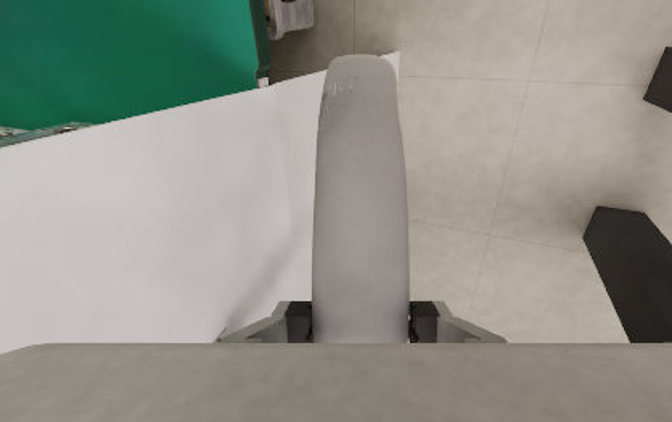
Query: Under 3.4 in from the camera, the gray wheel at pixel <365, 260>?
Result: no
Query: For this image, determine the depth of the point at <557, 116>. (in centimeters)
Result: Roughly 96.1 cm.
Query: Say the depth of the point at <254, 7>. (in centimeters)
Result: I'd say 37.0 cm.
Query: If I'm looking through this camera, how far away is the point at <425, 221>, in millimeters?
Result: Somewhere near 1348 mm.
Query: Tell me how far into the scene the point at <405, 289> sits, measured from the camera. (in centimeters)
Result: Roughly 12.6 cm.
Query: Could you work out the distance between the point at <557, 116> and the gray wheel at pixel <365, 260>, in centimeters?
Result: The distance is about 115.7 cm.
